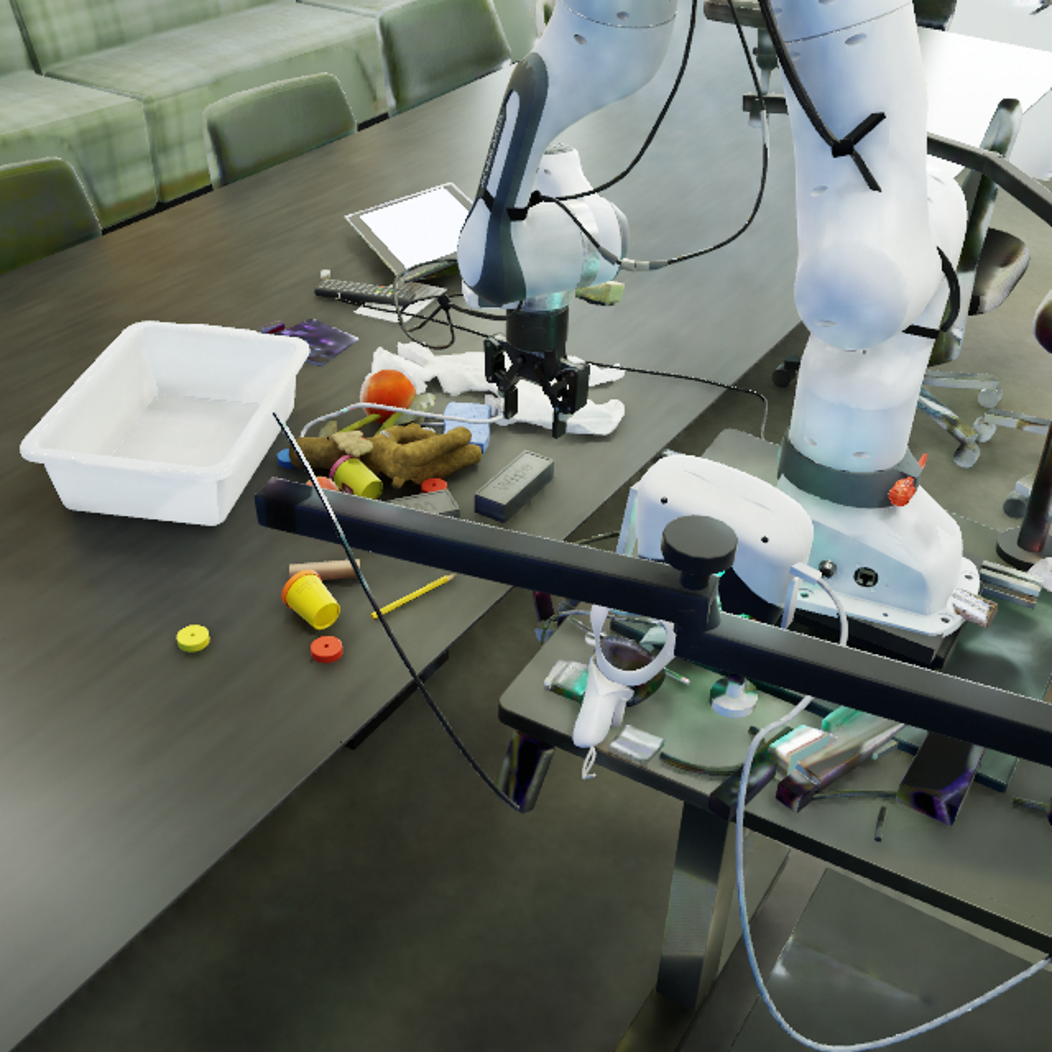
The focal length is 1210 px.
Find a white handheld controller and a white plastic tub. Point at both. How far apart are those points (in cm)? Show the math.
White handheld controller: pixel (609, 691), depth ≈ 109.7 cm
White plastic tub: pixel (143, 452), depth ≈ 164.7 cm
Gap in the image plane ≈ 64.4 cm
Depth gap = 164.7 − 109.7 = 55.0 cm
Total distance = √(gap in the image plane² + depth gap²) = √(64.4² + 55.0²) = 84.7 cm
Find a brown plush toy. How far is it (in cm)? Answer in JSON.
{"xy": [390, 457], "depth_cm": 157.2}
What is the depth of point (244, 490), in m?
1.584
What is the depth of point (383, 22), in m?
2.909
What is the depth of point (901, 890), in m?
0.992
